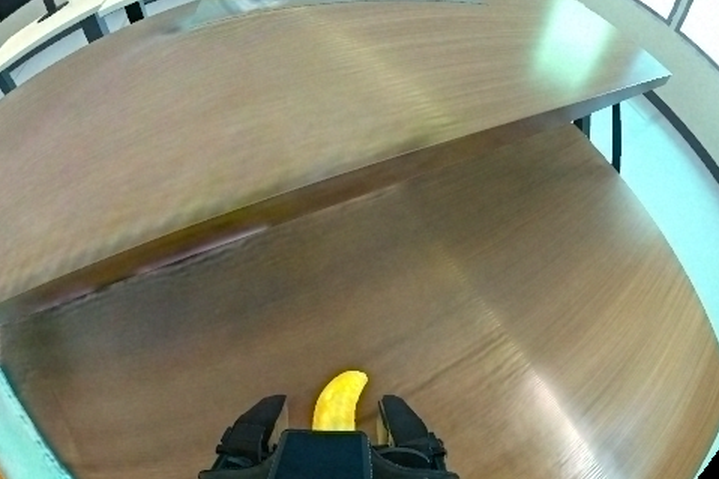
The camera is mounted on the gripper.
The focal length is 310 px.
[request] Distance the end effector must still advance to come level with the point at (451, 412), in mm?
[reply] 16 millimetres along the approach axis.
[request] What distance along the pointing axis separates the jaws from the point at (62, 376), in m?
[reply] 0.008 metres ahead.
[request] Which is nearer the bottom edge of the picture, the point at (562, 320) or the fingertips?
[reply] The fingertips are nearer the bottom of the picture than the point at (562, 320).
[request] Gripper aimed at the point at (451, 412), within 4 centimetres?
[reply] no
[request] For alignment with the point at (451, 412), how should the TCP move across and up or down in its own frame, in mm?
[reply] You'd move 74 millimetres right and 16 millimetres down.
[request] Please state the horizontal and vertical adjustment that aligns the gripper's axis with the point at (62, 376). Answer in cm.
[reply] It's 22.3 centimetres left and 2.7 centimetres down.
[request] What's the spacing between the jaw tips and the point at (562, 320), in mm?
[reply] Approximately 180 millimetres.
